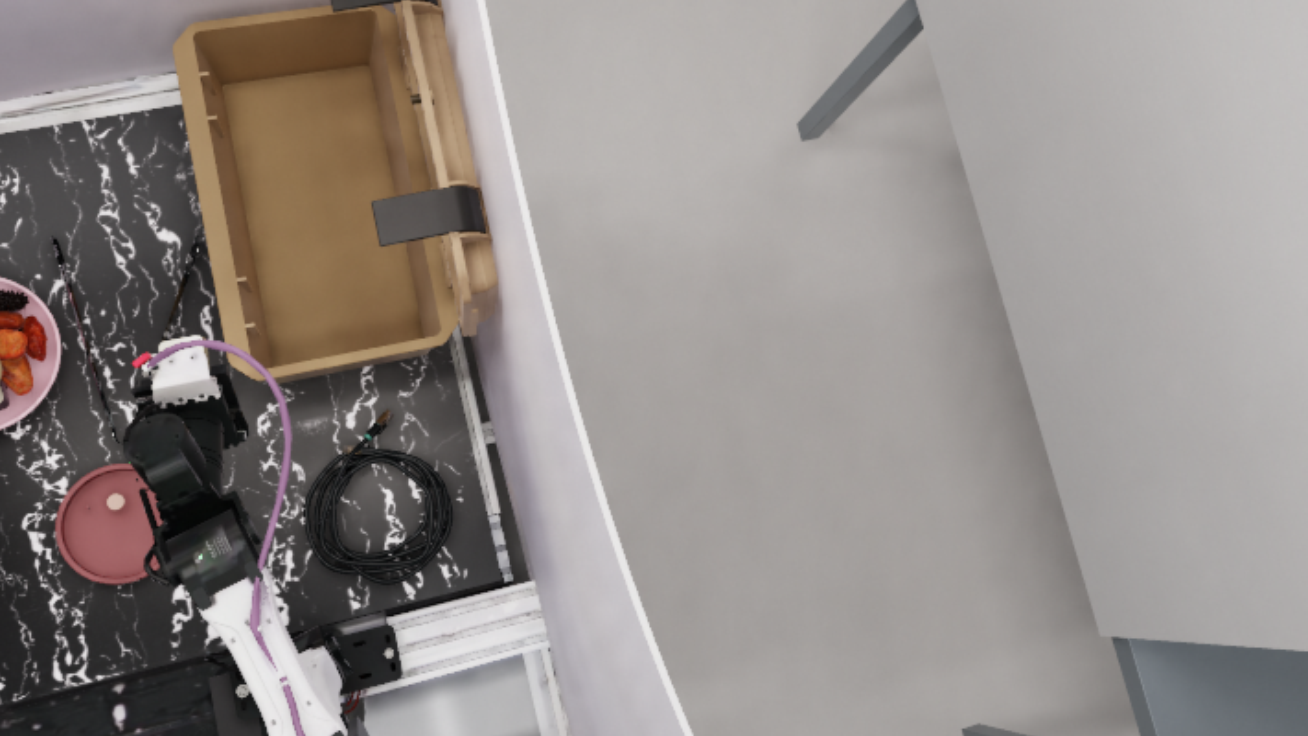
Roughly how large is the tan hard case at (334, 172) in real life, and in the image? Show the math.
Real size ≈ 45.9 cm
Opposite edges: (302, 9), (373, 364)
Size in pixels = √((373 - 302)² + (364 - 9)²) = 362 px
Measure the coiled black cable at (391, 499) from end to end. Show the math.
Real size ≈ 18.1 cm
Opposite edges: (320, 562), (431, 465)
Size in pixels = √((431 - 320)² + (562 - 465)²) = 147 px
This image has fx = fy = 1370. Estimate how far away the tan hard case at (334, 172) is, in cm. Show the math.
Depth = focal length × real size / size in pixels = 1370 × 45.9 / 362 = 173.7 cm
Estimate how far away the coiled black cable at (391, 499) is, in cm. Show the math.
Depth = focal length × real size / size in pixels = 1370 × 18.1 / 147 = 168.7 cm
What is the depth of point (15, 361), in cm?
166.7
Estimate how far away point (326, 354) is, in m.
1.78
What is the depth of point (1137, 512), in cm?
186.3
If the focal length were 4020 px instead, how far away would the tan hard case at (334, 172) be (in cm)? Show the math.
Depth = focal length × real size / size in pixels = 4020 × 45.9 / 362 = 509.7 cm
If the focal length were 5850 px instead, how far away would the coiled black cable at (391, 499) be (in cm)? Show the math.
Depth = focal length × real size / size in pixels = 5850 × 18.1 / 147 = 720.3 cm
